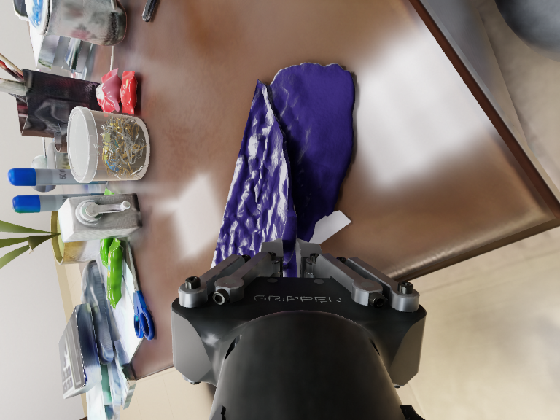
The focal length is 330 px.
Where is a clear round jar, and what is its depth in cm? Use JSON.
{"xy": [116, 146], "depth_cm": 41.7}
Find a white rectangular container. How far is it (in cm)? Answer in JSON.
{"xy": [85, 214], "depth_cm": 42.9}
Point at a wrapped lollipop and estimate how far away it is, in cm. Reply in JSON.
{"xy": [106, 90], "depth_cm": 48.0}
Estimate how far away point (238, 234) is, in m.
0.32
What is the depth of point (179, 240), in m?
0.41
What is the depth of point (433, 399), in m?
0.96
